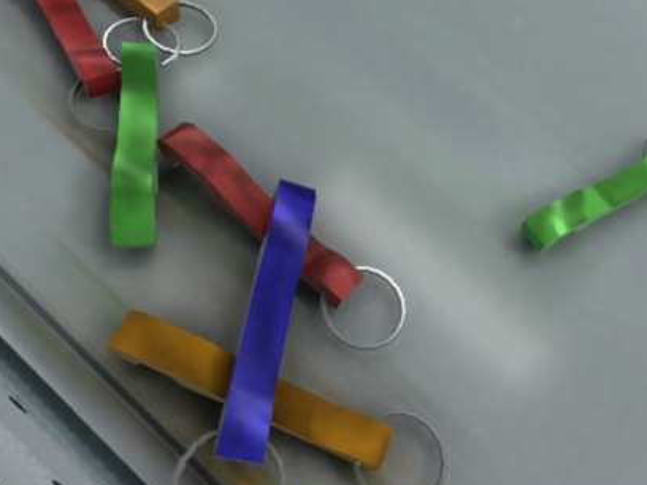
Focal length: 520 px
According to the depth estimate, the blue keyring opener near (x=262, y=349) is 108 millimetres from the camera.
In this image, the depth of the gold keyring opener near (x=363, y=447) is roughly 108 millimetres.
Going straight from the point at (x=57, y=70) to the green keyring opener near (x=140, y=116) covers 31 millimetres.
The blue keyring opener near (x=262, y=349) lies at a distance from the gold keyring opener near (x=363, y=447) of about 29 millimetres.
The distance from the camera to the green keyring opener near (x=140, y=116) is 138 millimetres.
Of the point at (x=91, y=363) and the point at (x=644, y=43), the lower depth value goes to the point at (x=91, y=363).
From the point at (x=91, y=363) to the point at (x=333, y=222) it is 66 millimetres.
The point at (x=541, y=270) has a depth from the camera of 142 millimetres.
